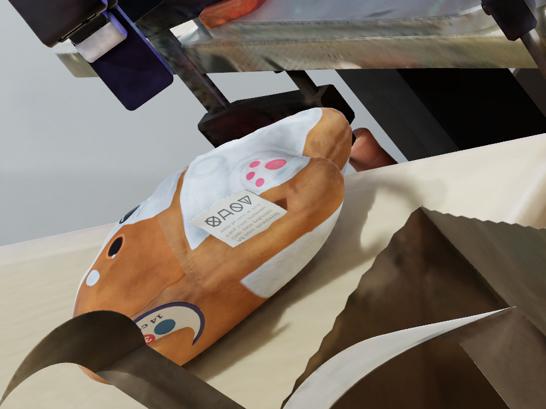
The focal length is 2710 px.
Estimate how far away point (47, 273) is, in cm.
127.5
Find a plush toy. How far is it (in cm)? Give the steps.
Pixel: (226, 257)
Edge pixels: (172, 173), (272, 294)
Size in pixels = √((272 - 172)² + (294 - 173)²) = 157 px
Physical size ≈ 6.3 cm
Depth = focal length · physical size / size in pixels = 2710 · 6.3 / 157 = 108.7 cm
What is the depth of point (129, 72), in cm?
101.4
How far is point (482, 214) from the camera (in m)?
1.022
